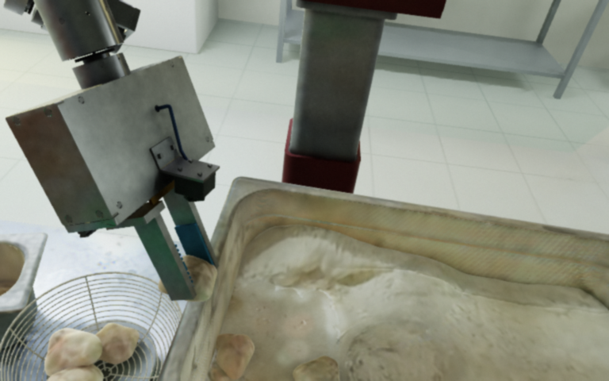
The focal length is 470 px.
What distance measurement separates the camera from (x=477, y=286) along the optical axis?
24.43 inches

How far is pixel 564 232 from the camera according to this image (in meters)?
0.580

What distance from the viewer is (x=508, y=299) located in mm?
611

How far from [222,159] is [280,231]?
67.44 inches

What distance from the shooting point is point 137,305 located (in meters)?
0.598

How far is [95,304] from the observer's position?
1.941ft

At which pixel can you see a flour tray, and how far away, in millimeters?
(534, 255), 599 millimeters

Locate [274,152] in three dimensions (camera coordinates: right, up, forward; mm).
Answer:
(-149, 188, 2359)

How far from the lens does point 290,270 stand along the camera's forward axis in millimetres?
603

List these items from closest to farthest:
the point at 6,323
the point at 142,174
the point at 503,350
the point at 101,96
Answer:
the point at 101,96
the point at 142,174
the point at 6,323
the point at 503,350

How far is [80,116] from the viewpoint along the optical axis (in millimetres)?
286

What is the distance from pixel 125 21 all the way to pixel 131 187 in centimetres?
29.6

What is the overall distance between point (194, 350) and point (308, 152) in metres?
0.475

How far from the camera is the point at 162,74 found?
366 millimetres

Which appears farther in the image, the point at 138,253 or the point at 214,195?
the point at 214,195

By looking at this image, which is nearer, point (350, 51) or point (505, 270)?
point (505, 270)

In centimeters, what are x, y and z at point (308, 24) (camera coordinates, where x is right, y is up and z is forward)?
(0.5, 24.6, 70.0)

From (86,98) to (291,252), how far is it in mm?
359
